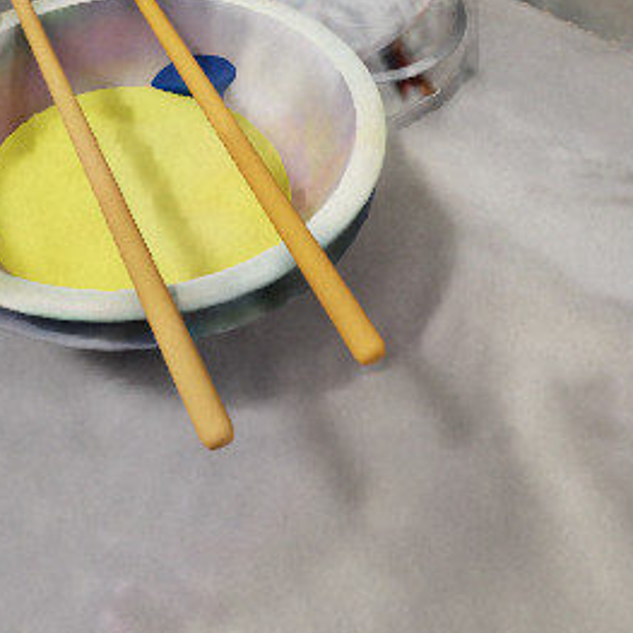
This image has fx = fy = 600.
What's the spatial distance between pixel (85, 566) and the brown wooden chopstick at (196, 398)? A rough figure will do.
Approx. 8 centimetres

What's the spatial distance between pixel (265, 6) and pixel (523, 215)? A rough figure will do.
Approx. 14 centimetres

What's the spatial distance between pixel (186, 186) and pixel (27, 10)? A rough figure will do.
Approx. 9 centimetres

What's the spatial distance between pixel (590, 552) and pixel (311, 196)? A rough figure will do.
Approx. 15 centimetres

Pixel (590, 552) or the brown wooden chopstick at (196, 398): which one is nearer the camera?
The brown wooden chopstick at (196, 398)

